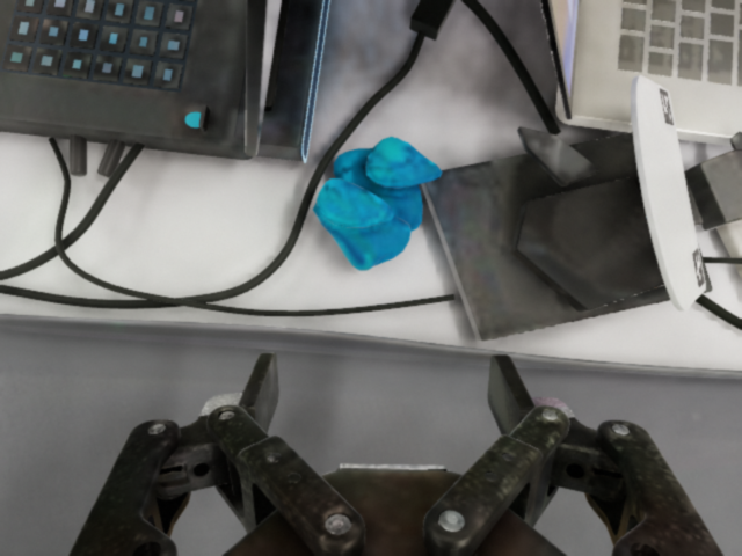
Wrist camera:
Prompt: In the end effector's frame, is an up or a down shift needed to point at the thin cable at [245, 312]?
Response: Down.

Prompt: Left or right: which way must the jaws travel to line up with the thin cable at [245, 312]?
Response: Left.

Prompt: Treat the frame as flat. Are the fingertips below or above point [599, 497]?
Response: Above.

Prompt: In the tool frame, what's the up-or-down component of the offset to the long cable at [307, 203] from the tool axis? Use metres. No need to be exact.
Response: Up 0.04 meters.

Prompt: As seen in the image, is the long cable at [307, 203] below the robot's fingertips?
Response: No.

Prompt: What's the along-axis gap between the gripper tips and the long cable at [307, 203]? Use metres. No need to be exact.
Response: 0.12 meters.

